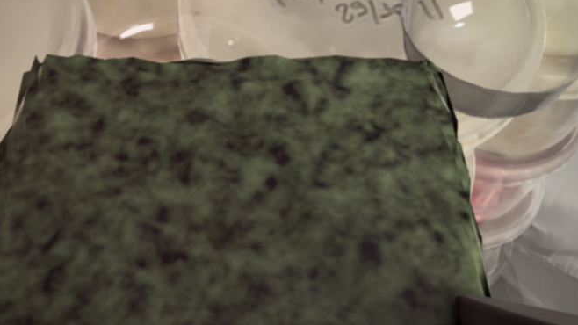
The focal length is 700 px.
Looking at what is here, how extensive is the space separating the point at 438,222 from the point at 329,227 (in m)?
0.013

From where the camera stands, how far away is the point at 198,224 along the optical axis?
8.3 centimetres

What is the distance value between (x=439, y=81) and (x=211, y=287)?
0.146 ft

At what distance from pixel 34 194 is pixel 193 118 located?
0.073 ft

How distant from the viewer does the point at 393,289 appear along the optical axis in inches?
3.04

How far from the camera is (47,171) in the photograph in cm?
8.6

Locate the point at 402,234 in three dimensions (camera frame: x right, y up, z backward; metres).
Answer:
(0.013, -0.008, -0.081)

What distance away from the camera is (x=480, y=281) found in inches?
3.09

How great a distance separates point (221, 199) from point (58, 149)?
23 mm

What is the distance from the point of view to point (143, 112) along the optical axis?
0.306 feet

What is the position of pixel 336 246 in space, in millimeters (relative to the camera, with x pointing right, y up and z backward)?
(5, -10, -80)

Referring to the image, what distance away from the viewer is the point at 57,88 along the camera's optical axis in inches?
3.76

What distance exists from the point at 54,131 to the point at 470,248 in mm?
54

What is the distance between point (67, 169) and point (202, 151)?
1.7cm

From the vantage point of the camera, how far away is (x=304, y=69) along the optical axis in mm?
98

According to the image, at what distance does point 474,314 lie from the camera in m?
0.070

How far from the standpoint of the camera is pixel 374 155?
0.089 m

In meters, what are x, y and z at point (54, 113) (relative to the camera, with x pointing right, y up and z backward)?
(-0.032, 0.007, -0.092)
